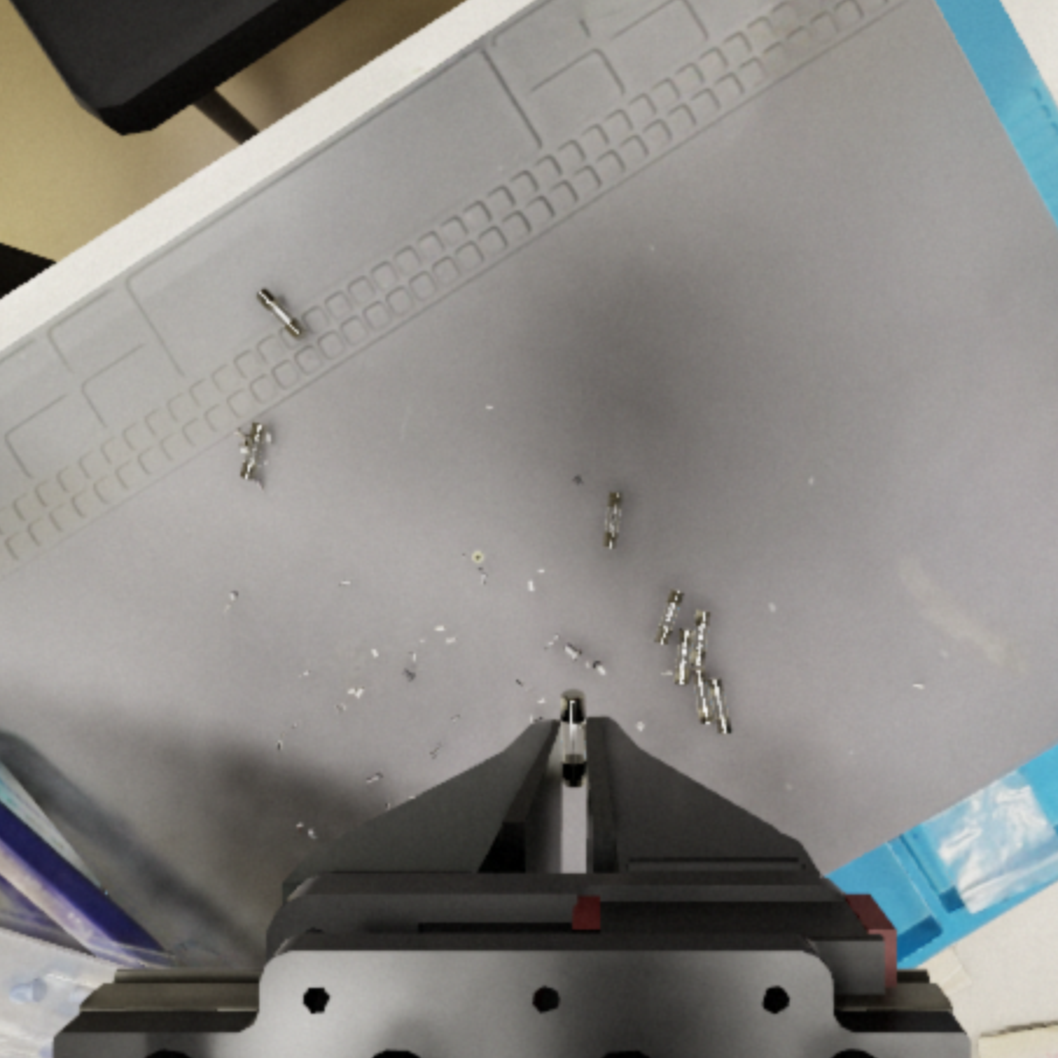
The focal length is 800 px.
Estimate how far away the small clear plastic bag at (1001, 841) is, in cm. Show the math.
True size ≈ 4.1 cm
Opposite edges: (946, 869), (1048, 818)
Size in the image = √((1048 - 946)² + (869 - 818)²) = 114 px
Depth = focal length × true size / size in the image = 800 × 4.1 / 114 = 28.8 cm
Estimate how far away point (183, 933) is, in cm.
29.2
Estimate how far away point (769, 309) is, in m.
0.272
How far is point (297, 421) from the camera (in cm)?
27.2
